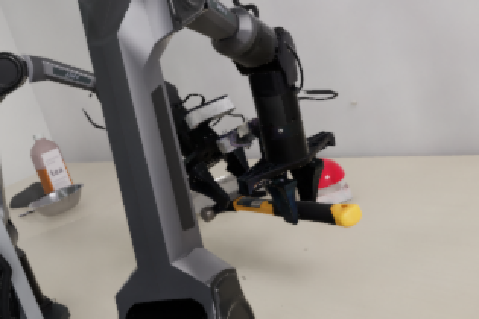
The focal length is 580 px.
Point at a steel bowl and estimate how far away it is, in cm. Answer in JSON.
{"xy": [44, 208], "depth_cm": 168.1}
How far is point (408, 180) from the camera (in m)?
1.038
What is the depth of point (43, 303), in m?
0.959
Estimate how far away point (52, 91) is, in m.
2.580
